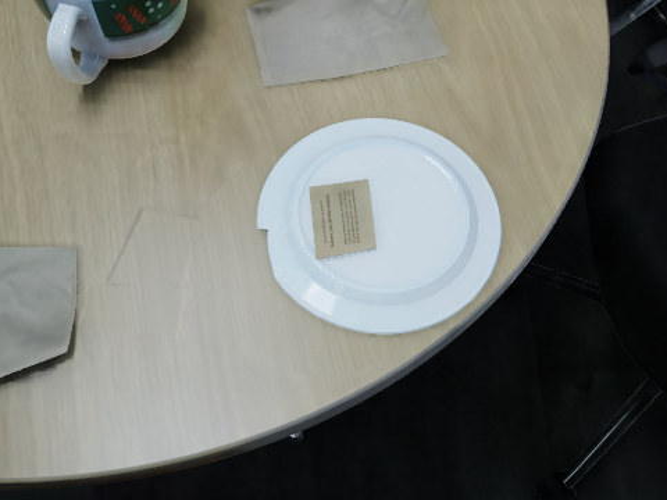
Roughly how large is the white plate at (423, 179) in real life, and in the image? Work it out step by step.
Actual span ≈ 18.4 cm
Opposite edges: (270, 262), (491, 188)
Span in pixels = sqrt((491 - 270)^2 + (262 - 188)^2) = 233 px
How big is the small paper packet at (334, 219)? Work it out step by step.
Actual span ≈ 4.5 cm
Opposite edges: (312, 222), (372, 215)
Span in pixels = sqrt((372 - 312)^2 + (222 - 215)^2) = 60 px
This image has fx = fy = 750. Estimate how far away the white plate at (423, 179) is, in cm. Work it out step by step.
Distance = focal length * actual span / span in pixels = 750 * 18.4 / 233 = 59.2 cm
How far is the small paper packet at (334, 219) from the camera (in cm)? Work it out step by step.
Distance = focal length * actual span / span in pixels = 750 * 4.5 / 60 = 56.2 cm
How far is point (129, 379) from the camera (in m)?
0.505
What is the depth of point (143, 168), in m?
0.577
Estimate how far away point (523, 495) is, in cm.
121.9
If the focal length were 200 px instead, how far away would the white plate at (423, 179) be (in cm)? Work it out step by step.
Distance = focal length * actual span / span in pixels = 200 * 18.4 / 233 = 15.8 cm
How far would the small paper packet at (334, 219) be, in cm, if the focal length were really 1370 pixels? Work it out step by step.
Distance = focal length * actual span / span in pixels = 1370 * 4.5 / 60 = 102.8 cm
